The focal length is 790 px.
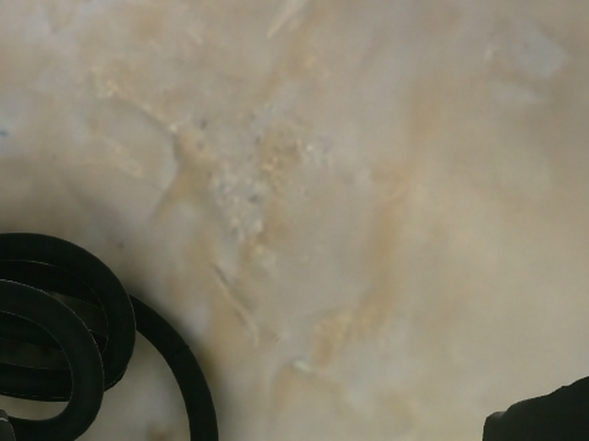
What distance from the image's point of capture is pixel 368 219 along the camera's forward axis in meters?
0.213

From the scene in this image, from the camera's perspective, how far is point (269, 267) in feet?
0.700

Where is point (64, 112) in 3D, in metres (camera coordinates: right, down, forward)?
(-0.065, -0.031, 0.226)

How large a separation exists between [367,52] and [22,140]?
101mm

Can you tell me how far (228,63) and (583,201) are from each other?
0.340 ft

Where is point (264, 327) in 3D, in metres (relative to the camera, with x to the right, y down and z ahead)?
(-0.008, 0.028, 0.211)

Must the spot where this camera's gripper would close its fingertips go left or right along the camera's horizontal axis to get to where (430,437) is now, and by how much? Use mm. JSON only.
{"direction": "right", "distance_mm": 40}

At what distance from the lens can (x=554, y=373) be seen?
0.202m

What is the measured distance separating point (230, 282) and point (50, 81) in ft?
0.258

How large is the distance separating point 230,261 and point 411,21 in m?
0.084

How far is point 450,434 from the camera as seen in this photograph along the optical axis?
202mm

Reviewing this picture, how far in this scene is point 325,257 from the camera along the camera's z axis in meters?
0.212

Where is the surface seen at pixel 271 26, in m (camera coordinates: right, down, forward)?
(-0.006, -0.055, 0.225)

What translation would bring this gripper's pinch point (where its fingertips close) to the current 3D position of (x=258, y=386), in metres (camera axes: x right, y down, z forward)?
(-0.004, 0.022, 0.111)

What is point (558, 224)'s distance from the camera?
0.208 meters

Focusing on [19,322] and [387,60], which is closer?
[19,322]

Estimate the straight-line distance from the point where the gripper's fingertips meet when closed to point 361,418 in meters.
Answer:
0.113

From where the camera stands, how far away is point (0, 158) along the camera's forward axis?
226mm

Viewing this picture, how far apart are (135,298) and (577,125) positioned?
0.127m

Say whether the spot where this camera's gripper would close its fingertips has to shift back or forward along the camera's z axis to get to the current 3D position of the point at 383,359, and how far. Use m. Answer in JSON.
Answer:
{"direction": "forward", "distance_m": 0.109}

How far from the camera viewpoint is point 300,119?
219 millimetres

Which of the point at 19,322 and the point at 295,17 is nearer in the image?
the point at 19,322

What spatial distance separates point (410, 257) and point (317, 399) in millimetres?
45

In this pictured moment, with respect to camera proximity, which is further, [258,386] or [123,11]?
[123,11]

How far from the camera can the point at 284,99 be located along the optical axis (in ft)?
0.725
